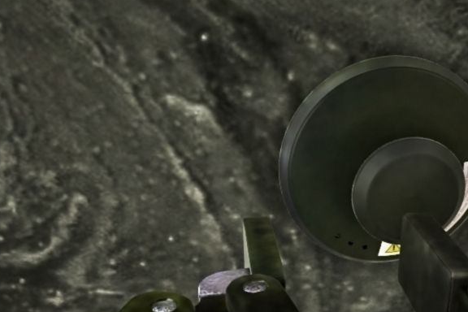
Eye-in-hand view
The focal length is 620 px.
What direction, left or right, puts the gripper in line with the black round lid located at [368, 151]?

right

How far back from the lens is the black round lid located at [368, 151]? Measure in cm. Leave out the unit.

22.1

How far to the left or right of where the gripper is pointing is pixel [87, 77]? Measure in cm. Leave out the unit. Count left as positive.

+8.0

How much further along its pointing direction must the tool tip go to reach the level of pixel [87, 77]? Measure in cm. Leave out the unit.

7.9

